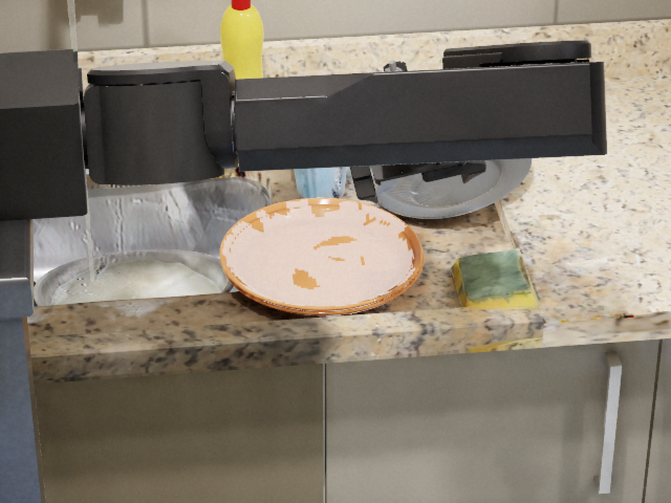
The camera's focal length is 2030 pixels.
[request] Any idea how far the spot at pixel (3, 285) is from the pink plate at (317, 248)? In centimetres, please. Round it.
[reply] 79 cm.
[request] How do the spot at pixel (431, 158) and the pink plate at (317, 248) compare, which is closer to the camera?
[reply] The spot at pixel (431, 158).
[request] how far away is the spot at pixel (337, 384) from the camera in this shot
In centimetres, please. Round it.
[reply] 247 cm.
